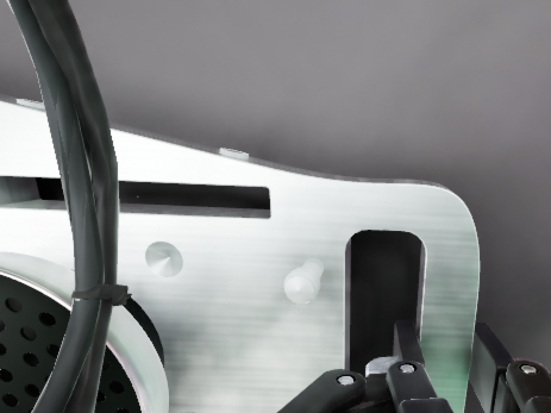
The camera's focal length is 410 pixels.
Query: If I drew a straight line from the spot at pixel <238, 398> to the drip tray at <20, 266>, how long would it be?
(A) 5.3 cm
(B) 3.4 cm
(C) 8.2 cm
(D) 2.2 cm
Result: (C) 8.2 cm
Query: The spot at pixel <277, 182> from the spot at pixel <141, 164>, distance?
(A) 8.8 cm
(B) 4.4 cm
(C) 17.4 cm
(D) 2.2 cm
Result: (B) 4.4 cm
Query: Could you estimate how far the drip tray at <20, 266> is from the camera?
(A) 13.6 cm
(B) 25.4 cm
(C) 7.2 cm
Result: (A) 13.6 cm
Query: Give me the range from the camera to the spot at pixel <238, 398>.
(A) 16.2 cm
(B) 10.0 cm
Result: (A) 16.2 cm
